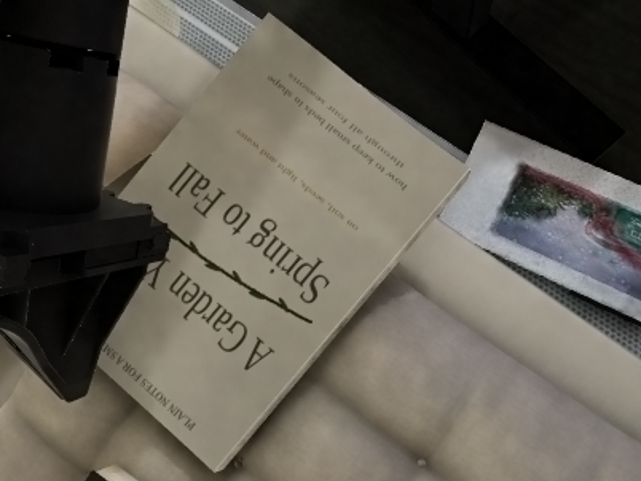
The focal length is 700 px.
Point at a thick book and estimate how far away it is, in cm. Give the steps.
Pixel: (281, 188)
Edges: (124, 388), (369, 94)
Apparent span = √((369 − 124)² + (388 − 94)²) = 383 px
Actual span ≈ 20.4 cm
Depth = focal length × actual span / apparent span = 700 × 20.4 / 383 = 37.3 cm
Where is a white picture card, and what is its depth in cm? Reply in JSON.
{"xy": [509, 207], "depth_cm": 62.8}
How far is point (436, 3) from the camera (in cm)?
113.4
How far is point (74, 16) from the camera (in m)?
0.222
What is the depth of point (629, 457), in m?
0.366
